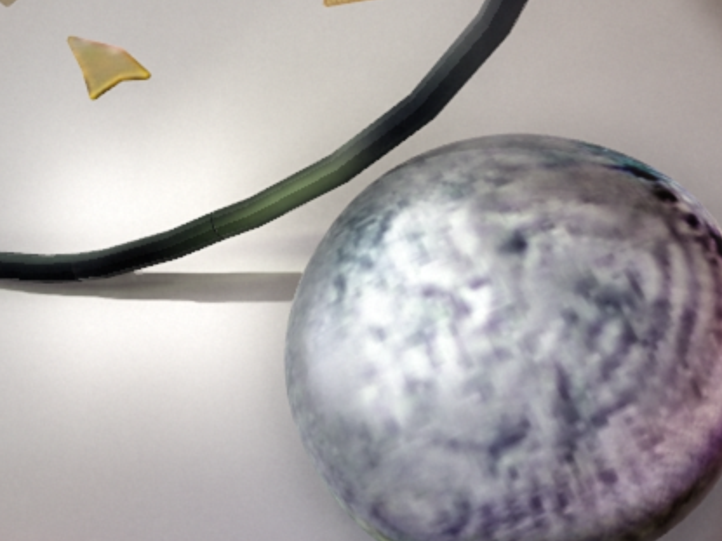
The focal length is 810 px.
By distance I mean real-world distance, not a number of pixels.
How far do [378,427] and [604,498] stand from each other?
0.035 m

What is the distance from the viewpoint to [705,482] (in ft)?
0.390

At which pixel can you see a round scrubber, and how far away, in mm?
(468,387), 123 mm

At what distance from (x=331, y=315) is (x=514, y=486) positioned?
1.62 inches

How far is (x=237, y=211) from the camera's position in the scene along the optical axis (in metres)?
0.161

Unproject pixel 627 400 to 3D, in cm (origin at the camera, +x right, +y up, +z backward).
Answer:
(3.9, -1.9, -11.8)

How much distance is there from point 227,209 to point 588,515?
9.0cm

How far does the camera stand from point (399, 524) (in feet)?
0.403

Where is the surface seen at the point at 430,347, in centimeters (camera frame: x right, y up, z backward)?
(1.1, -1.2, -12.8)

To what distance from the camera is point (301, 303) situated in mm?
143

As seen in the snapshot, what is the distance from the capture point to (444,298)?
0.428 feet

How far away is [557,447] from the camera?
0.118 meters

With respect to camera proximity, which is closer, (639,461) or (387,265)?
(639,461)

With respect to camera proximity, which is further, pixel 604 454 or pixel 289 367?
pixel 289 367

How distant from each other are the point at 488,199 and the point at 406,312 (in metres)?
0.024

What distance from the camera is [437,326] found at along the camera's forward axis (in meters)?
0.129

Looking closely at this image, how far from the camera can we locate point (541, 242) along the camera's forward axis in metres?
0.131
